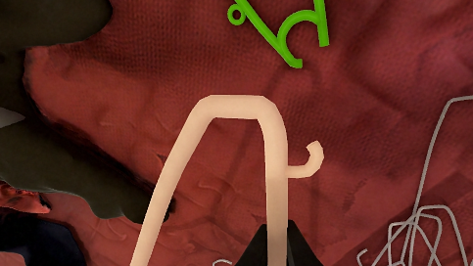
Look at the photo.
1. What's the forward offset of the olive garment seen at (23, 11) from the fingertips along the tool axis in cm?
16.2cm.
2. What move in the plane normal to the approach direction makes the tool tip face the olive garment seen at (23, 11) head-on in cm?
25.6cm left, then 11.4cm up.
